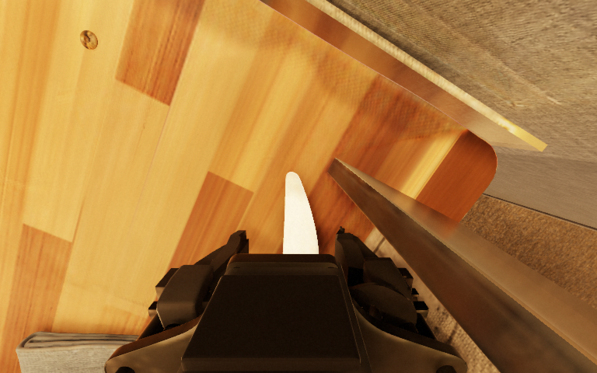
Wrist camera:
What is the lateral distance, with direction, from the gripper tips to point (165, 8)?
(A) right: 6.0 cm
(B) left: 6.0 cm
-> B
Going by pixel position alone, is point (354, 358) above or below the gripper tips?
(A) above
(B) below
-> B
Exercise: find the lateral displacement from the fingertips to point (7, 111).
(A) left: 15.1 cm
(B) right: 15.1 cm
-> A
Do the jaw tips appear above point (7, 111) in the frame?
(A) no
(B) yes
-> A
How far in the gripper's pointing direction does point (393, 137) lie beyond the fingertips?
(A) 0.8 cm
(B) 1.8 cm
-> B
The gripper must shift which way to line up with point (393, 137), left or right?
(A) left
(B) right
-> B
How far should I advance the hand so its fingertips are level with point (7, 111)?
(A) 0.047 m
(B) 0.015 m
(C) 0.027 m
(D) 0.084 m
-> B
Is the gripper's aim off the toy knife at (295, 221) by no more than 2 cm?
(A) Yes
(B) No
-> A
